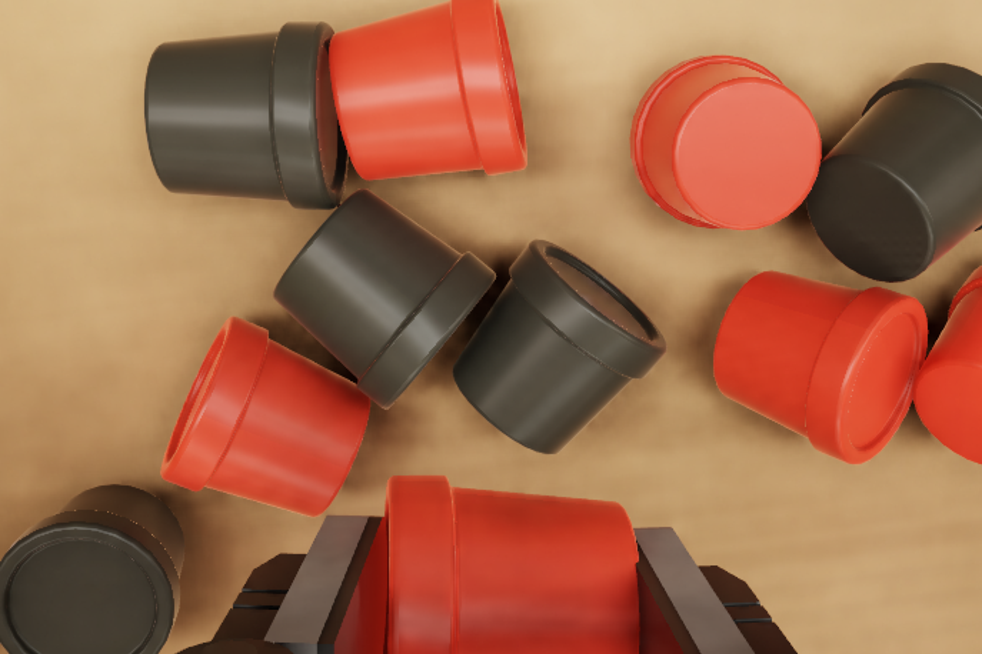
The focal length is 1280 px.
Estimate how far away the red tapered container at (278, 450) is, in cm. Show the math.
True span ~ 2.6 cm
Opposite edges: (241, 496), (301, 355)
Apparent span = sqrt((301 - 241)**2 + (496 - 355)**2) = 153 px
Depth = focal length * true span / apparent span = 1280 * 2.6 / 153 = 21.8 cm
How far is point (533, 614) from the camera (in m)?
0.134
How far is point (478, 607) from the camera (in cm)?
13.3
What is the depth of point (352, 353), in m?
0.209
